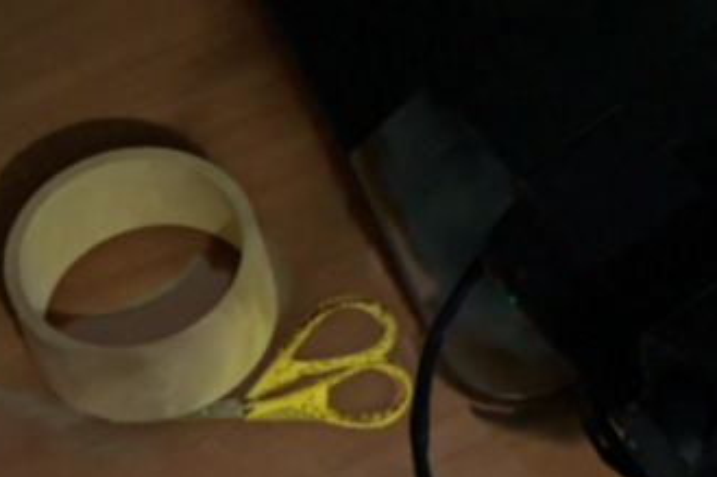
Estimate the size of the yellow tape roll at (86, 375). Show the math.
Real size ≈ 9.6 cm
Edges: (98, 154), (184, 413)
Size in pixels = √((184 - 98)² + (413 - 154)²) = 273 px
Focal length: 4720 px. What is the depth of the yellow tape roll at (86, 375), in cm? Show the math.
Distance = focal length · real size / size in pixels = 4720 · 9.6 / 273 = 166.0 cm
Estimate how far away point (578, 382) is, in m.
1.216
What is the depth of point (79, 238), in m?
1.656
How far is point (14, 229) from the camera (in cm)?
162.3
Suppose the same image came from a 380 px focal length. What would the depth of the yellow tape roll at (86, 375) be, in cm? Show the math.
Distance = focal length · real size / size in pixels = 380 · 9.6 / 273 = 13.4 cm
